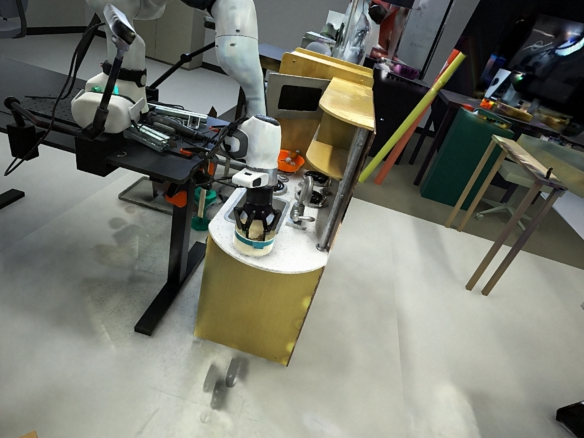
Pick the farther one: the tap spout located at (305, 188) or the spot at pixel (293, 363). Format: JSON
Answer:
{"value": "spot at pixel (293, 363)"}
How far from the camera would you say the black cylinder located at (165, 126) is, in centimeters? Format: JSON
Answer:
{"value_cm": 121}
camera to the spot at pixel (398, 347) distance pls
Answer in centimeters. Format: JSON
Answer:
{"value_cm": 166}
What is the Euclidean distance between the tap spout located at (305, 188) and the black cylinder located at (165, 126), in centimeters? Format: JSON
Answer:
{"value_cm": 51}
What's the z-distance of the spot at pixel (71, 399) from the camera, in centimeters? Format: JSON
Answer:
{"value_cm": 114}
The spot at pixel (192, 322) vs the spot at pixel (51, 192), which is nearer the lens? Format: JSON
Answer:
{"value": "spot at pixel (192, 322)"}
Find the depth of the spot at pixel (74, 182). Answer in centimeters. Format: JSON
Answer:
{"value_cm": 212}
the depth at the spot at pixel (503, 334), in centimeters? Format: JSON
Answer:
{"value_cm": 191}
